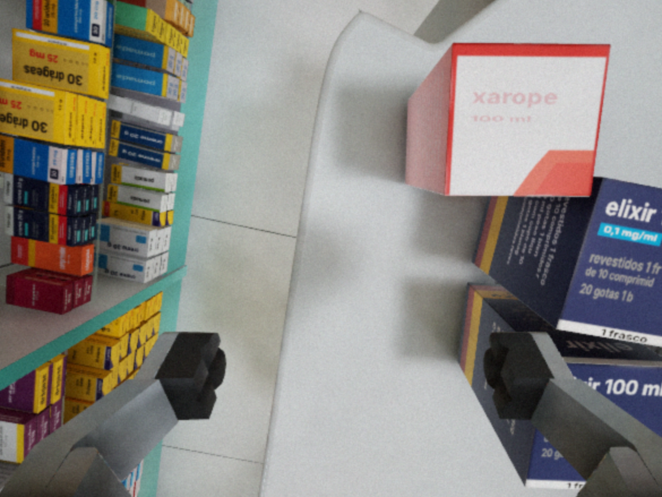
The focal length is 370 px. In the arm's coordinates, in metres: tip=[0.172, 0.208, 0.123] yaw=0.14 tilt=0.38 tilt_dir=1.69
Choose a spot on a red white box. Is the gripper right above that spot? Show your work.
Red white box: pixel (500, 147)
Where the gripper would land: (354, 239)
Error right in the image ≈ 0.058 m
Error up in the image ≈ 0.060 m
Image right, in the arm's axes = (cos(yaw), sin(yaw)) = (cos(0.14), sin(0.14)) = (0.990, 0.140)
Image up, in the arm's axes = (-sin(yaw), cos(yaw)) = (-0.140, 0.990)
Move = error right × image right + error up × image up = 0.058 × (0.990, 0.140) + 0.060 × (-0.140, 0.990) = (0.049, 0.068) m
Target = tip + move = (0.172, 0.208) + (0.049, 0.068) = (0.221, 0.276) m
Length of the move = √(0.049² + 0.068²) = 0.084 m
Lined up (within 0.02 m)? 0.084 ≥ 0.02, so no
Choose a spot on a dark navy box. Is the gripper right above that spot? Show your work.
Dark navy box: pixel (652, 245)
Where the gripper would land: (354, 239)
Error right in the image ≈ 0.124 m
Error up in the image ≈ 0.020 m
Image right, in the arm's axes = (cos(yaw), sin(yaw)) = (cos(0.14), sin(0.14)) = (0.990, 0.140)
Image up, in the arm's axes = (-sin(yaw), cos(yaw)) = (-0.140, 0.990)
Move = error right × image right + error up × image up = 0.124 × (0.990, 0.140) + 0.020 × (-0.140, 0.990) = (0.120, 0.037) m
Target = tip + move = (0.172, 0.208) + (0.120, 0.037) = (0.292, 0.245) m
Length of the move = √(0.120² + 0.037²) = 0.126 m
Lined up (within 0.02 m)? 0.126 ≥ 0.02, so no
